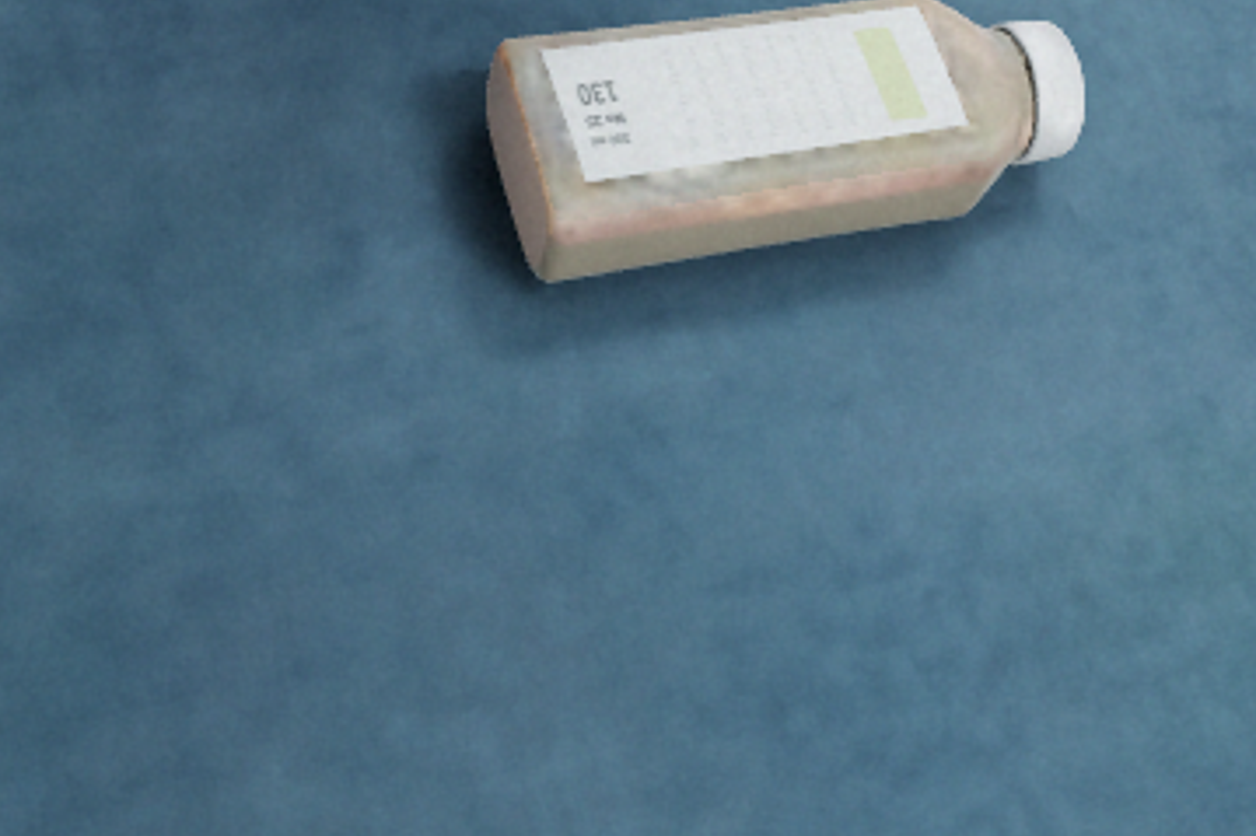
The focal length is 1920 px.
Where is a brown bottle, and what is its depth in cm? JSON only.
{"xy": [628, 173], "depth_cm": 48.7}
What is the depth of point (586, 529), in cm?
47.6
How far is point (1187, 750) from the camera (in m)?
0.488
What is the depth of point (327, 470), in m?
0.466
